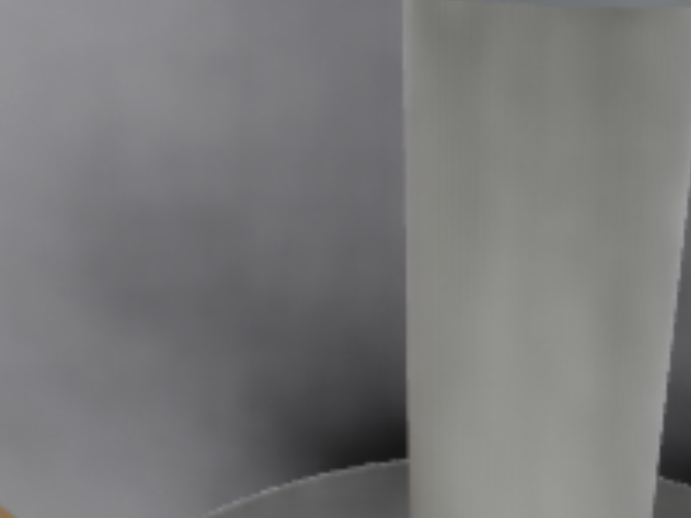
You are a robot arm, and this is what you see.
The range from the camera to the spot at (161, 179) is 23.3 cm.
The 3D distance between the spot at (585, 356) and the spot at (345, 60) comes to 7.4 cm.
In camera coordinates, the spot at (345, 60) has a depth of 21.4 cm.
In this image, the depth of the spot at (26, 106) is roughly 23.2 cm.
The spot at (678, 373) lies at roughly 23.0 cm from the camera.
The camera depth at the spot at (526, 81) is 13.5 cm.
